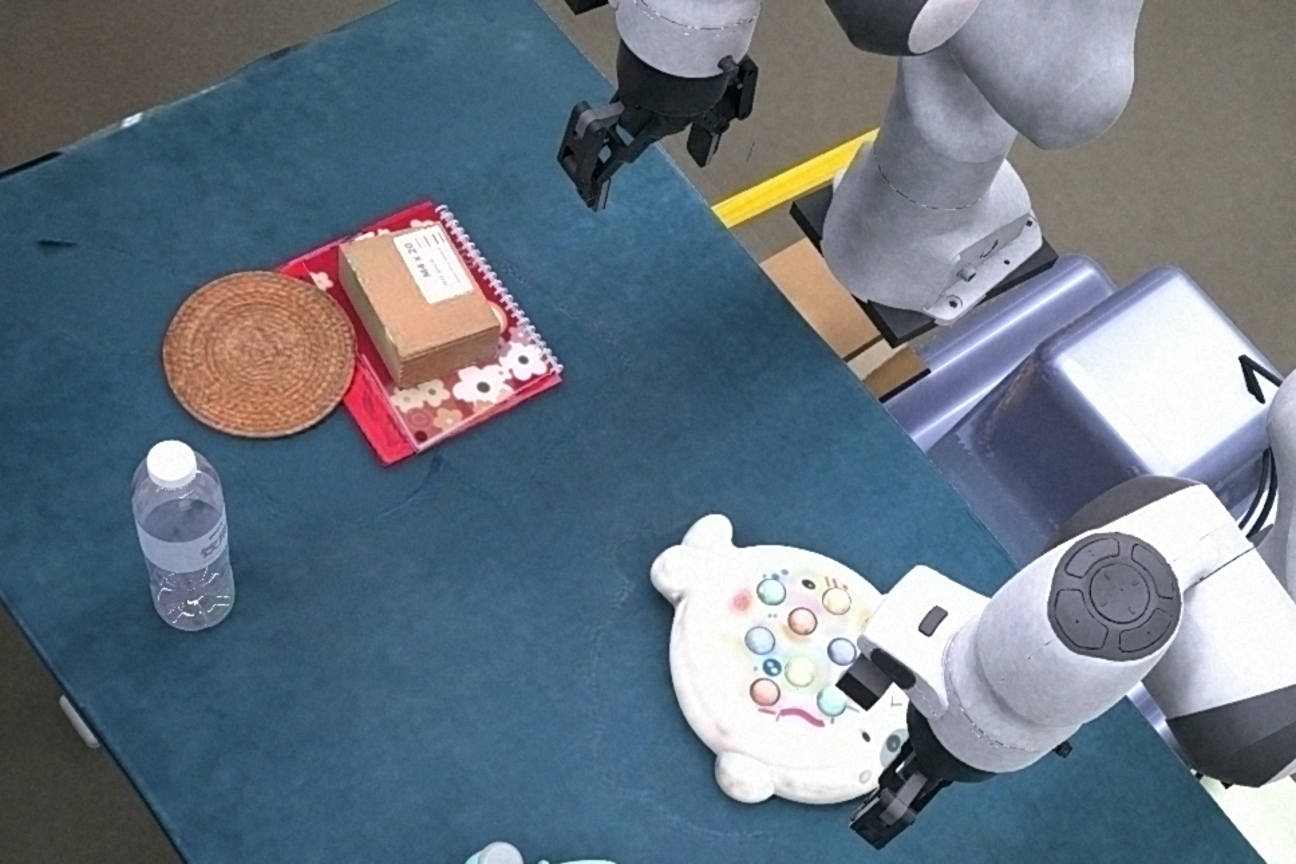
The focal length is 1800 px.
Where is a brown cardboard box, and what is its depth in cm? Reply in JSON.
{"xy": [410, 280], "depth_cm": 150.1}
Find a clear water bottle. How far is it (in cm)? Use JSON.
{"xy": [196, 551], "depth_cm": 127.7}
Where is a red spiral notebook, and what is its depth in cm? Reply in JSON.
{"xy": [383, 418], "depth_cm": 150.4}
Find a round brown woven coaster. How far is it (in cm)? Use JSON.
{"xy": [267, 371], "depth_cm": 149.4}
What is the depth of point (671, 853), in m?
1.41
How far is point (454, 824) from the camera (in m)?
1.38
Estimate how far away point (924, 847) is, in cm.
146.3
